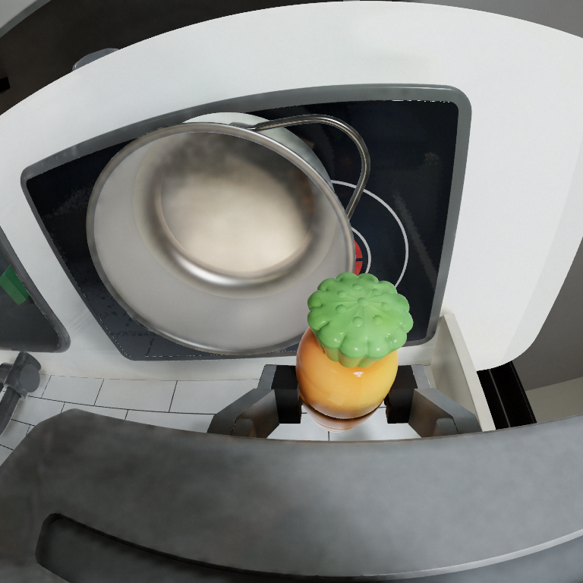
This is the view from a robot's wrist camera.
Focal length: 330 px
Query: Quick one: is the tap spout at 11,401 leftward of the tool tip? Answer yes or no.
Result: Yes
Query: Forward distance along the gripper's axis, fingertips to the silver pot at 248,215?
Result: 66 millimeters forward.
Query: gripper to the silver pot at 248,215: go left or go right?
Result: For the silver pot at 248,215, it's left.
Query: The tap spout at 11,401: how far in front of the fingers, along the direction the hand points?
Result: Around 45 millimeters to go.
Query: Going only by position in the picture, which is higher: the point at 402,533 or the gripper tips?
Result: The gripper tips are higher in the picture.
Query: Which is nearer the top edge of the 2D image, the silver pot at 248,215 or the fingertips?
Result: The silver pot at 248,215 is closer to the top edge than the fingertips.
